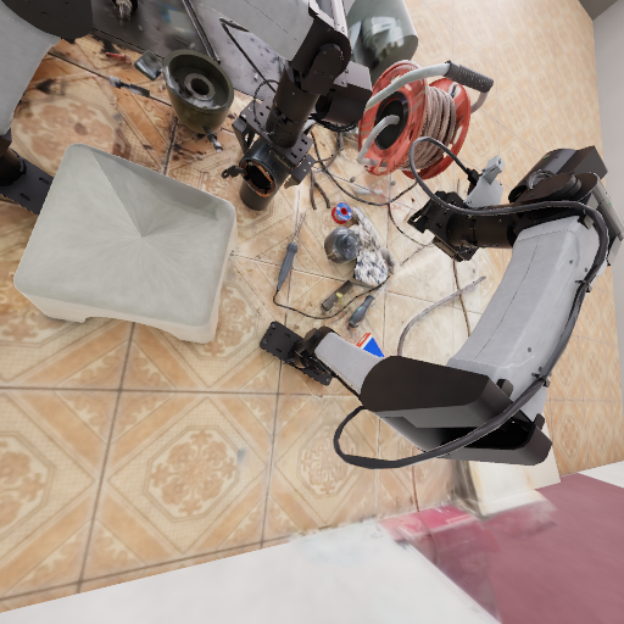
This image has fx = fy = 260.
(1) Give me the depth of the dark green housing seen at (x=185, y=87). Round it. Tell me briefly.
Solution: Around 51 cm.
(2) Out of the mottled rag seen at (x=369, y=268) and the spot at (x=133, y=235), which is closer in? Tell me briefly.
Solution: It looks like the spot at (x=133, y=235) is nearer.
(3) Report the point-to-point distance between the dark green housing seen at (x=185, y=87) and the mottled rag seen at (x=369, y=268). Round it. Tell me briefly.
Solution: Somewhere around 57 cm.
(4) Could you estimate how far the dark grey end cap seen at (x=347, y=244) is from the camera? Round it. Tell me briefly.
Solution: The depth is 66 cm.
(5) Of the spot at (x=1, y=15) and the spot at (x=143, y=171), which has the smaller depth? Tell me briefly.
Solution: That's the spot at (x=1, y=15).
